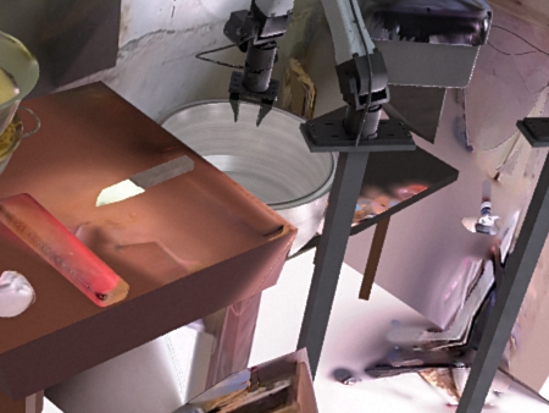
Question: How much distance separates the camera from the spot at pixel (510, 280), in m?
Answer: 2.48 meters

Question: Based on this photo, what's the distance between the kitchen knife at (153, 176) and the long red block at (53, 247), in m?
Answer: 0.28 meters

Question: Can you tell how far the spot at pixel (293, 119) is from the camera, in m?
Answer: 2.60 meters

Question: Check which of the spot at pixel (309, 99) and the long red block at (53, 247) is farther from the camera.
Answer: the spot at pixel (309, 99)

Question: In this image, which is closer: the kitchen knife at (153, 176) or the spot at pixel (484, 37)?
Answer: the kitchen knife at (153, 176)

Question: From this vantage point, how far off is the spot at pixel (348, 31), in m?
Answer: 2.04 meters

